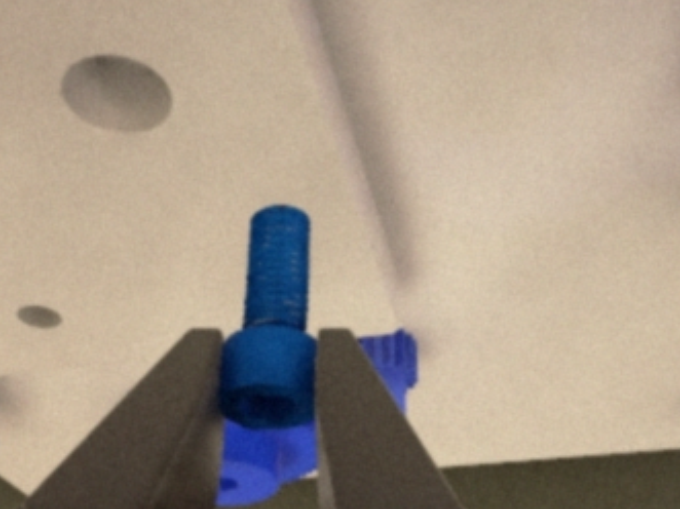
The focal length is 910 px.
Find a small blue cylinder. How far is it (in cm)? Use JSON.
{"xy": [282, 384], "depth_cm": 10.4}
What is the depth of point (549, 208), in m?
0.19
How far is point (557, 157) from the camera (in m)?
0.17
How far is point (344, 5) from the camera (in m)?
0.14
